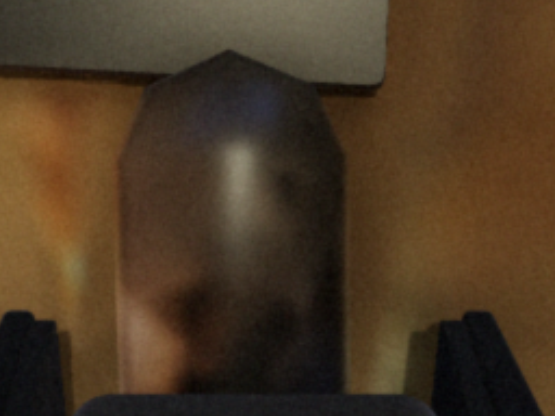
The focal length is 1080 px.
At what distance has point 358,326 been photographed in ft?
0.545

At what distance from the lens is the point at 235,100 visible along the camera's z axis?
14.4 cm

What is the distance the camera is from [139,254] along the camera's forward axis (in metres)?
0.146

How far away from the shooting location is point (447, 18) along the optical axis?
0.535 ft

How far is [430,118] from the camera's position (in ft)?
0.539

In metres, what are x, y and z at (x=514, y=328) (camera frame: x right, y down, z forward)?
(0.037, 0.019, 0.167)

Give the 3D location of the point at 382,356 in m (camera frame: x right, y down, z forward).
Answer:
(0.016, 0.023, 0.167)

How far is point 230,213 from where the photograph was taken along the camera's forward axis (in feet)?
0.468

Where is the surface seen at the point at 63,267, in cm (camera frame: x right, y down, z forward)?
(-3.3, 0.9, 16.3)

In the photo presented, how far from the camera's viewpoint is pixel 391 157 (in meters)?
0.164

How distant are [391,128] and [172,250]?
4.1 cm

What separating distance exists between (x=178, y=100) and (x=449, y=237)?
4.8 cm

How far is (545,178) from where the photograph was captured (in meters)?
0.166

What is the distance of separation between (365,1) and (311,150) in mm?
26

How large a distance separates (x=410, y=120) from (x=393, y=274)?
0.077 feet

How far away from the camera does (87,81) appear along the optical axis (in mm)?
161
